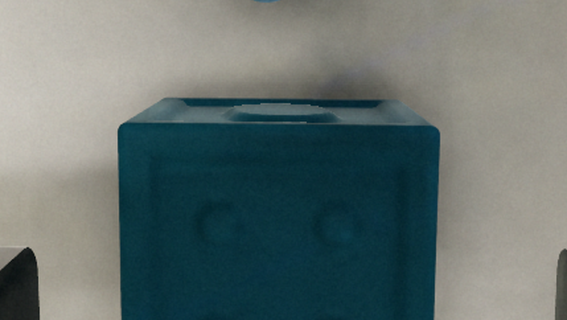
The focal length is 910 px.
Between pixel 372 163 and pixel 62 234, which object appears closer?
pixel 372 163

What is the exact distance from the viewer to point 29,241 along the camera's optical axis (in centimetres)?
20.9

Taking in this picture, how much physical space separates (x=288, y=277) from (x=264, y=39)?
66mm

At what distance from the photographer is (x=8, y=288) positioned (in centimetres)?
11.9

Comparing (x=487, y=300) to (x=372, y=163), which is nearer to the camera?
(x=372, y=163)

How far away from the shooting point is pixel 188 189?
0.504 ft

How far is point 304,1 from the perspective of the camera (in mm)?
200

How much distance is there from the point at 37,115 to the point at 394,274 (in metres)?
0.094

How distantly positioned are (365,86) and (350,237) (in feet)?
0.190

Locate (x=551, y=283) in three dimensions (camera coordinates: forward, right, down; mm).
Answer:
(210, 62, 29)

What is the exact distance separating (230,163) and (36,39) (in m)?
0.073

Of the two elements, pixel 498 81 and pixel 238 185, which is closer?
pixel 238 185

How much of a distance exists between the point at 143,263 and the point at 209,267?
1.1cm

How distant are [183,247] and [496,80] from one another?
8.7 cm

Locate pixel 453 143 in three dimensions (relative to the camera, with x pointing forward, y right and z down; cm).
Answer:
(20.5, 3.9, -0.4)

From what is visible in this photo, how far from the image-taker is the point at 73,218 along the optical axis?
20.8 cm

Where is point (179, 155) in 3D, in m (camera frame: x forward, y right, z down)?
(0.151, -0.017, -0.001)

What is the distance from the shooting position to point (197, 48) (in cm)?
20.2

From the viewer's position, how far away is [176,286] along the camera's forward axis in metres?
0.156

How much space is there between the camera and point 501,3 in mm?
200

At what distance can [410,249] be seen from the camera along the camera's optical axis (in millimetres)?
153
